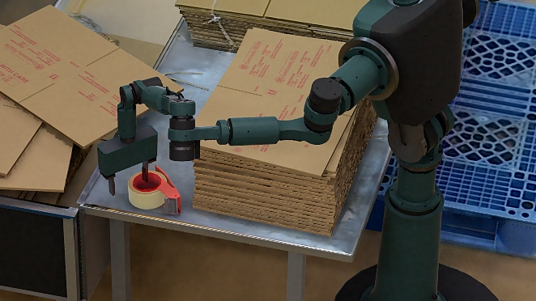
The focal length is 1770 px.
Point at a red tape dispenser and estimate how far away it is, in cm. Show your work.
Location: (153, 203)
Edges: (131, 203), (174, 186)
Apparent size = sqrt((174 - 131)^2 + (203 - 186)^2) = 46 px
Actual size ≈ 11.9 cm
Depth = focal length * actual size / apparent size = 1770 * 11.9 / 46 = 457.9 cm
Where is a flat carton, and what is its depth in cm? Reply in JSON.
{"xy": [40, 163], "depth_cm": 454.0}
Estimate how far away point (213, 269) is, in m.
5.396
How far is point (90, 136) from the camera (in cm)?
459.3
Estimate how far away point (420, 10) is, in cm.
429.8
